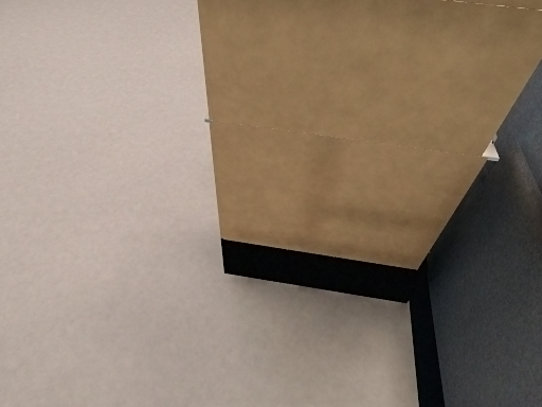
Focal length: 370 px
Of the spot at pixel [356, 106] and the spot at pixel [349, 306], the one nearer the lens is the spot at pixel [356, 106].
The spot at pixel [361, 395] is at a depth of 43.8 in.
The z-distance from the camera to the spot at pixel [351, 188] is 37.3 in.
